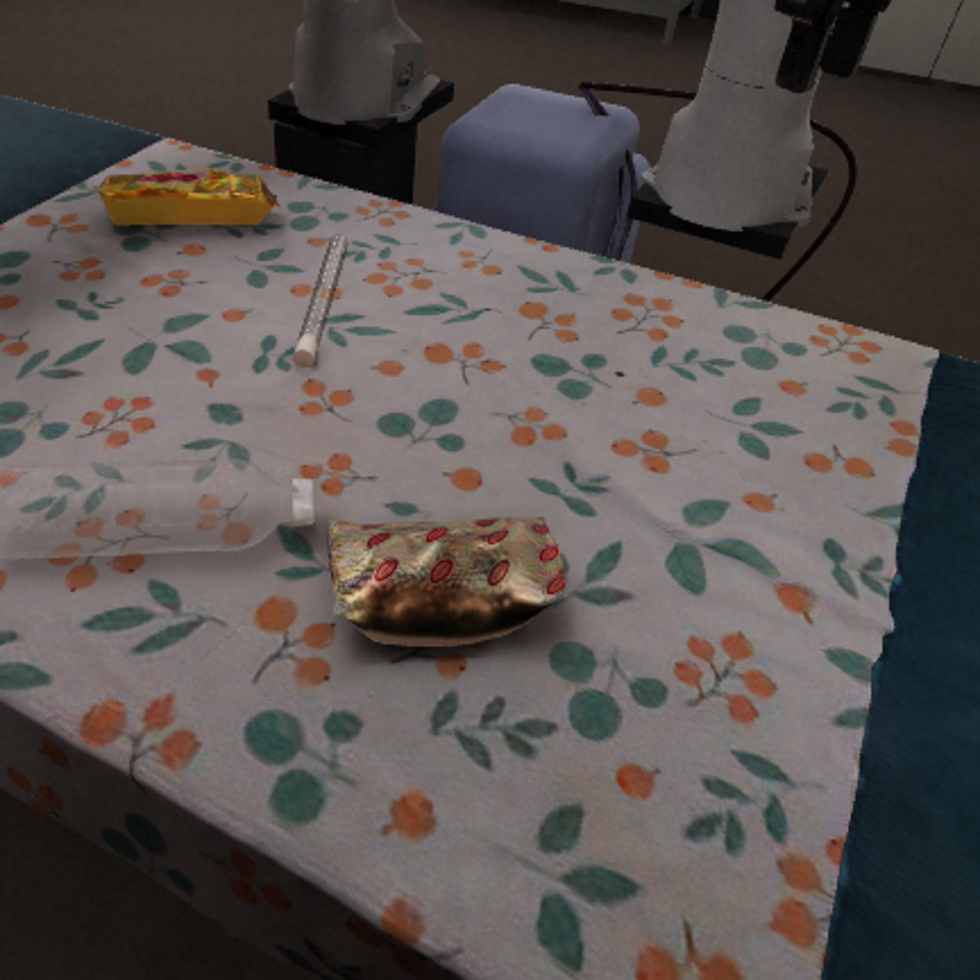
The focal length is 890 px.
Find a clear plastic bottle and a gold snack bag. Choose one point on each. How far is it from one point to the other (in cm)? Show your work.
Clear plastic bottle: pixel (221, 518), depth: about 58.0 cm
Gold snack bag: pixel (384, 579), depth: about 54.6 cm
Difference in the image plane: about 11.2 cm
Depth difference = 58.0 - 54.6 = 3.4 cm
Total distance = sqrt(difference in the image plane^2 + depth difference^2) = sqrt(11.2^2 + 3.4^2) = 11.7 cm
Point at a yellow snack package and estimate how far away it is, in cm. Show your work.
Location: (218, 196)
Edge pixels: (100, 196), (276, 196)
Size in pixels = 276 - 100 = 176 px
Real size: about 18.2 cm
Depth = focal length * real size / size in pixels = 890 * 18.2 / 176 = 92.0 cm
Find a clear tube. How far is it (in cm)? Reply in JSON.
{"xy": [320, 311], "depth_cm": 80.9}
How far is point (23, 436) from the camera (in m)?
0.70
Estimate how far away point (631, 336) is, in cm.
82.3
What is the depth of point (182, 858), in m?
0.52
